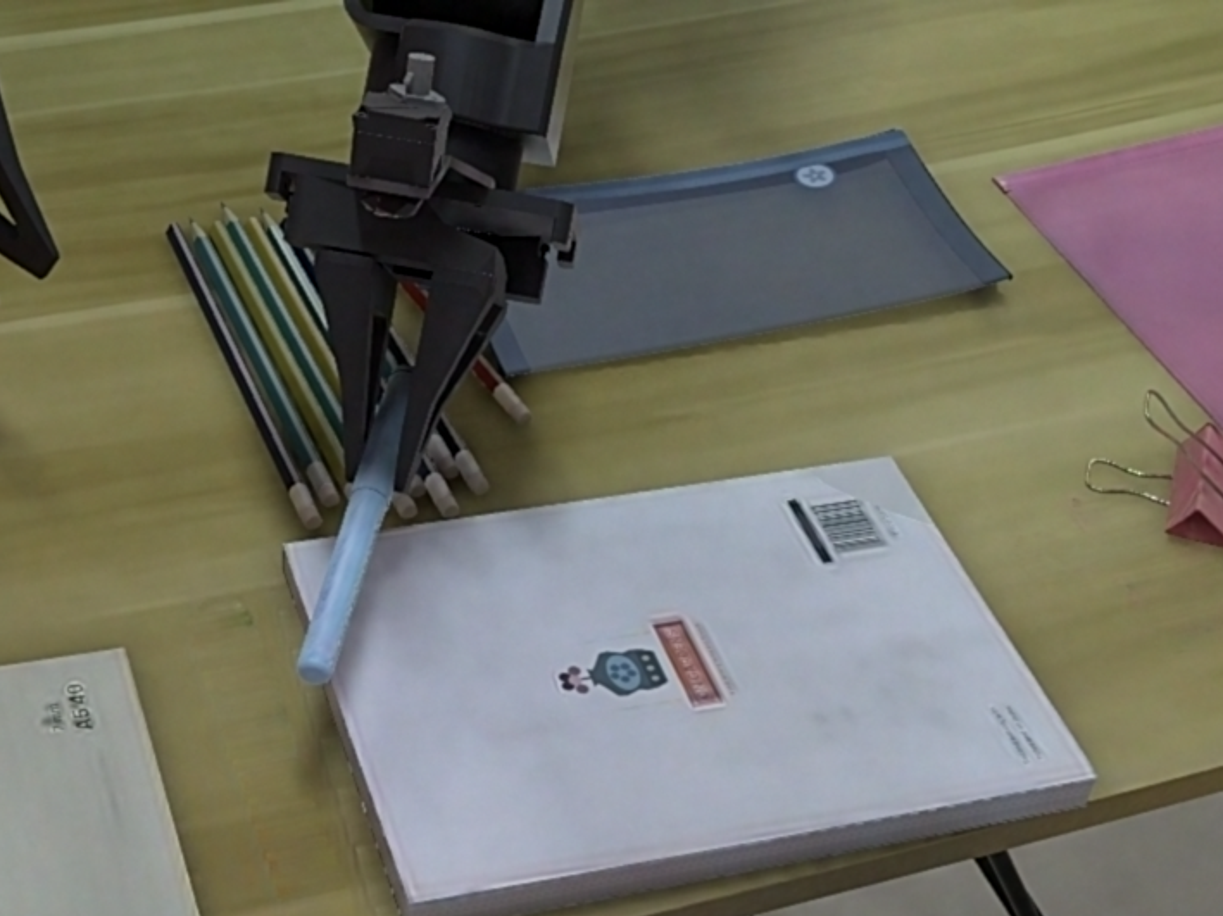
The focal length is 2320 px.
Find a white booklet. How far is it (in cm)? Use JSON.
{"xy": [513, 692], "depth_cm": 78.1}
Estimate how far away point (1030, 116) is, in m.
1.062
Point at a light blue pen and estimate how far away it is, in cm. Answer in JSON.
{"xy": [345, 554], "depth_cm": 75.9}
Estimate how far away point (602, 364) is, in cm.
92.9
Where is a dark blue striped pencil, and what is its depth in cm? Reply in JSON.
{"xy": [235, 352], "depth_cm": 91.1}
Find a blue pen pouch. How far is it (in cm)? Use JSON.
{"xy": [714, 285], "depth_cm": 95.4}
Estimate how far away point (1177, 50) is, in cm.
110.1
